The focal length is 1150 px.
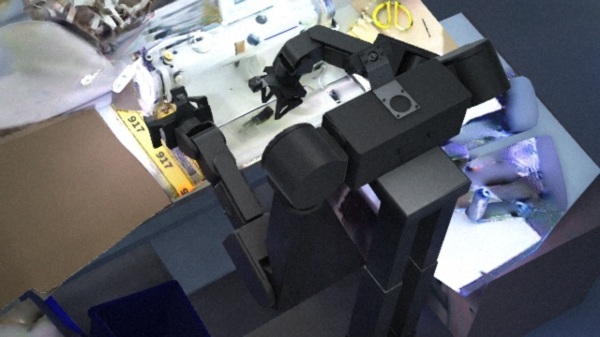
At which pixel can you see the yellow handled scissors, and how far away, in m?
[395,4], 3.029 m

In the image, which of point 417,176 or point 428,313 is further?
point 428,313

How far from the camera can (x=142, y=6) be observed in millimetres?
2955

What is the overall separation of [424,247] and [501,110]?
0.83m

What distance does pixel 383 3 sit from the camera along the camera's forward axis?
3.03 m

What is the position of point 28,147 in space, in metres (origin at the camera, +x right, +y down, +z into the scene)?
(-0.632, -0.049, 2.683)

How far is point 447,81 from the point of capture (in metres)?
2.14

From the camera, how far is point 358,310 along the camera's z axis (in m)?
2.51

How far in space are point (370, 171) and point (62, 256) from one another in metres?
0.80

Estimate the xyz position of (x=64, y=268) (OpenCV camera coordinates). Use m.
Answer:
(-0.515, 0.218, 2.518)

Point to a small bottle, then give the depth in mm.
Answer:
(477, 211), 2911 mm

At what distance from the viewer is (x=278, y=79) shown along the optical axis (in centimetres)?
267.6

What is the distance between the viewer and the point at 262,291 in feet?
7.56

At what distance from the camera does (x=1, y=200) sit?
259.3 cm

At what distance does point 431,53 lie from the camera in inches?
100.13

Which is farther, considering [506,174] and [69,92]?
[506,174]

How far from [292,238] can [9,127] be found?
88.2cm

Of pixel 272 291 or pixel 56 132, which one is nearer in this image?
pixel 272 291

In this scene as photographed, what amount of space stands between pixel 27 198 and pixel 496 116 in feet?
4.03
